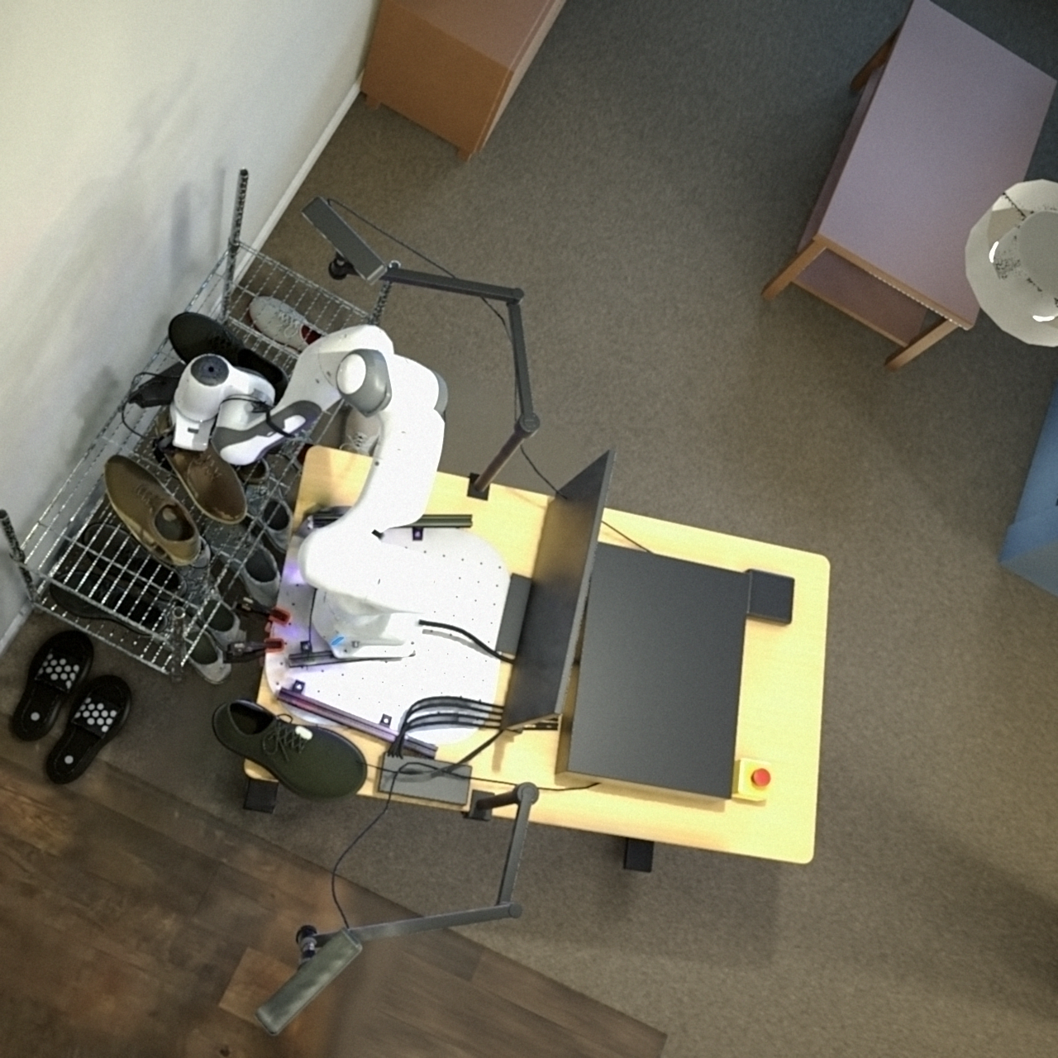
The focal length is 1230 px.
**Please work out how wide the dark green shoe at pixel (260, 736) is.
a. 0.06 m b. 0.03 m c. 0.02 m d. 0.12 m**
d. 0.12 m

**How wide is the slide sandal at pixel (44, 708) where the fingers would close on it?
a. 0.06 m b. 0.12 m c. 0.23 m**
b. 0.12 m

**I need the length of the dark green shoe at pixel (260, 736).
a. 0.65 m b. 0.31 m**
b. 0.31 m

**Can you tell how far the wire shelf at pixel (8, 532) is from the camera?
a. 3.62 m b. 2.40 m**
b. 2.40 m

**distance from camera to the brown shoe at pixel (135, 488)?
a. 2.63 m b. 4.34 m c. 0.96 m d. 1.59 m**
a. 2.63 m

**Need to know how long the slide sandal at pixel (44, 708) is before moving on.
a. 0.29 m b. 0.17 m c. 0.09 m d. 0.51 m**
a. 0.29 m

